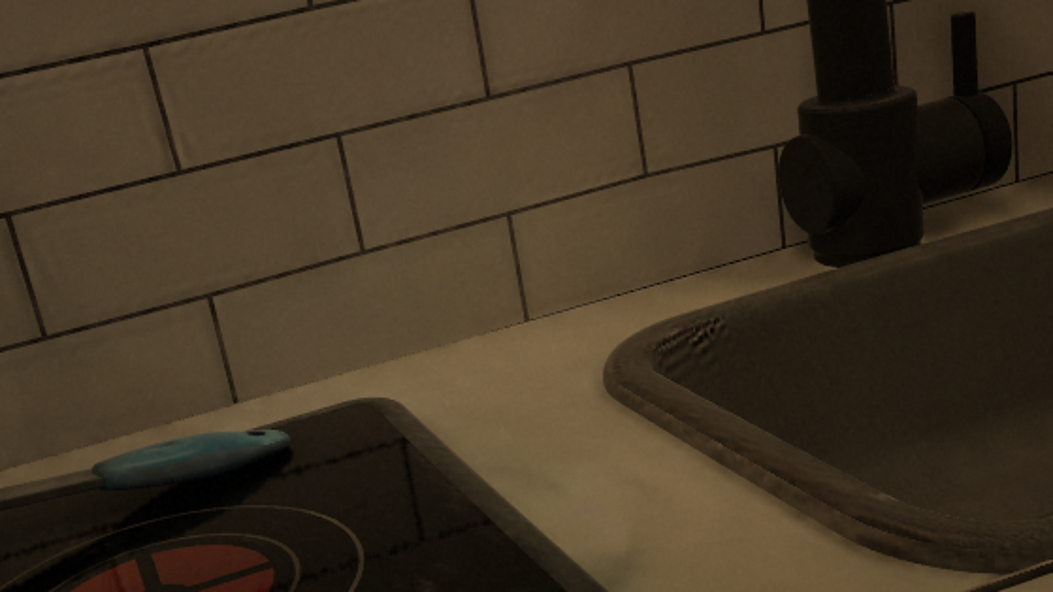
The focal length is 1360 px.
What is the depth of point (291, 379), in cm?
42.7
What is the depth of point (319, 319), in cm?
42.5
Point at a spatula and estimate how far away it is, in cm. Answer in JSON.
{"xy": [153, 462], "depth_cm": 34.5}
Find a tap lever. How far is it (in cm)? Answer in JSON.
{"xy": [963, 51], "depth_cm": 43.9}
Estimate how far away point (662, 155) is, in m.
0.448
